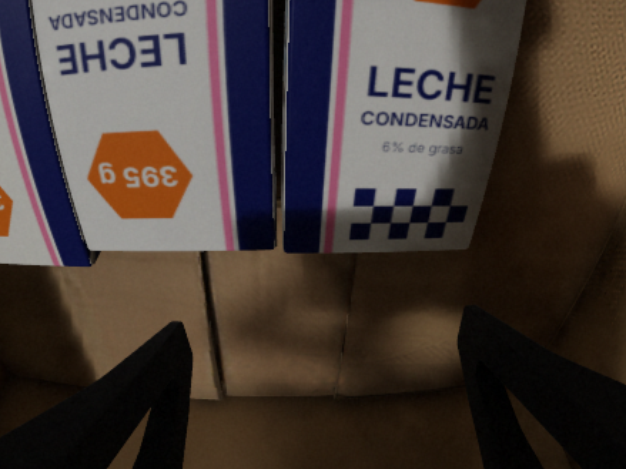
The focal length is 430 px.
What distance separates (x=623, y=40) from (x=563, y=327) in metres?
0.18

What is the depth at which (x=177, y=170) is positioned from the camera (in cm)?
11.3

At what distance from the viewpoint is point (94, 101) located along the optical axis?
0.323 feet

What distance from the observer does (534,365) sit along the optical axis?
7.0cm

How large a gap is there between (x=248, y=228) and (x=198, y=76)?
1.85 inches

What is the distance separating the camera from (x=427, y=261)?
0.19 m

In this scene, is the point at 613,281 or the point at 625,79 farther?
the point at 613,281

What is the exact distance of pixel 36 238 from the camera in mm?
123

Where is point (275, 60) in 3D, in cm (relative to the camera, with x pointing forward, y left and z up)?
(13.7, 1.3, 5.8)

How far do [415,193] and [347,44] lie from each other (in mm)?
48

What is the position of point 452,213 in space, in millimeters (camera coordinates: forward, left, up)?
(128, -43, 6)

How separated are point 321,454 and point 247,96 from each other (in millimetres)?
203

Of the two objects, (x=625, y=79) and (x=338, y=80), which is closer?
(x=338, y=80)

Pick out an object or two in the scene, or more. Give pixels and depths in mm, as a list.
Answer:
- white blue carton (415,70): 101 mm

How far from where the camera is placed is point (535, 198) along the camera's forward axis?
176 millimetres

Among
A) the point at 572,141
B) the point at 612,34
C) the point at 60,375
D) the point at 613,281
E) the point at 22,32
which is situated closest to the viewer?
the point at 22,32

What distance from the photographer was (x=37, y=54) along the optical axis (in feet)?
0.29

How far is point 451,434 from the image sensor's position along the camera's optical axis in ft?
0.78
